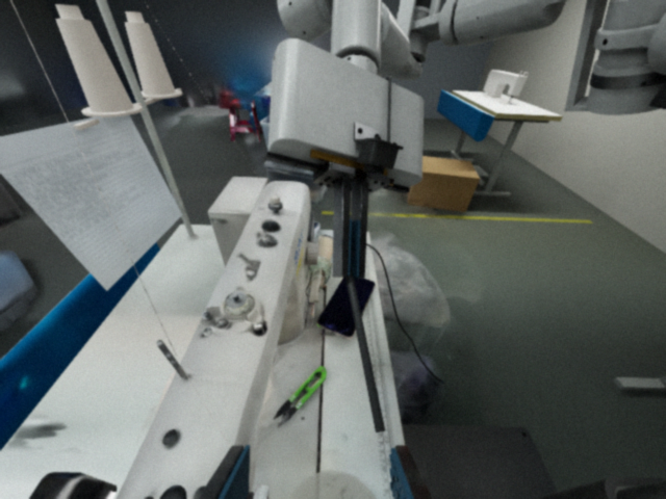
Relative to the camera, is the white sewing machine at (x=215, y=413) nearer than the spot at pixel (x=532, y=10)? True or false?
True
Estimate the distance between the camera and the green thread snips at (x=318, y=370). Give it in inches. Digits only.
17.3
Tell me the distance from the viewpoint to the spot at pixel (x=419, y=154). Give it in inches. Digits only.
10.5
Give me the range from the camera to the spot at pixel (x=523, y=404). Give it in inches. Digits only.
44.6
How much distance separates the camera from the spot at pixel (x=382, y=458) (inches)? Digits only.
14.0
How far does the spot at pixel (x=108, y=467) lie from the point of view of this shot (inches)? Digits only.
13.3
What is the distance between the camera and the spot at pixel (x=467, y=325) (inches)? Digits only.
56.5
